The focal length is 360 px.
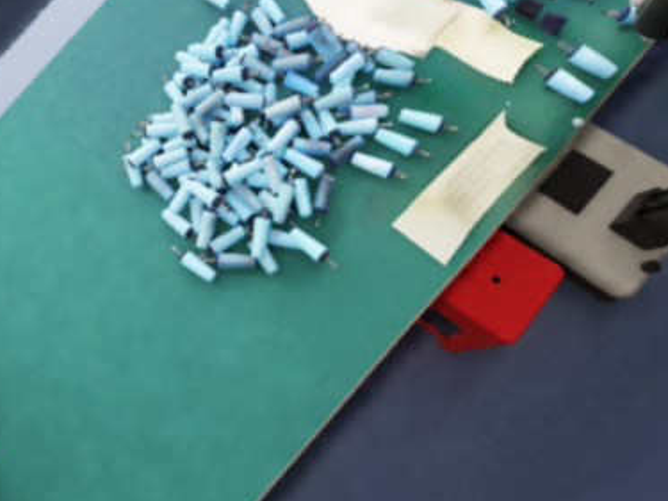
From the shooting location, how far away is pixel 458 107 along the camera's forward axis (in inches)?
36.69

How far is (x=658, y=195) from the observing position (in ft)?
4.658

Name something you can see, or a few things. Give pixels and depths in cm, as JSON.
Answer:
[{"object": "cream sheet", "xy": [415, 25], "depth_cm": 95.3}, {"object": "cream paper strip", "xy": [501, 54], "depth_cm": 95.5}]

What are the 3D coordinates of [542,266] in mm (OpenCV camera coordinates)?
(537, 37, 1193)

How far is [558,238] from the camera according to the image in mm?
1502

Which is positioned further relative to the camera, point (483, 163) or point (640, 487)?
point (640, 487)

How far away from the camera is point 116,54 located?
90.0cm

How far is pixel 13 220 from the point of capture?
2.654ft

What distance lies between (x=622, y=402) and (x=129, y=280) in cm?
176.4

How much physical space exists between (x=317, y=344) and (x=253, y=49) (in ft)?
2.394

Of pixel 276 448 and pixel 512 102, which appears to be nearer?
pixel 276 448

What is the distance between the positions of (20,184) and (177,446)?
2.673 ft

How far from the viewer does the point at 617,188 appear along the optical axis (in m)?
1.541

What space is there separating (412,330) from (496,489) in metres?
0.607

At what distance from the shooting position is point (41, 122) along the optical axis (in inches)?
33.66

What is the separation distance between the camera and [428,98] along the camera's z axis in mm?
931

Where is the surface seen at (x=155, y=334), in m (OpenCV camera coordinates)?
(-0.434, 0.201, 0.800)
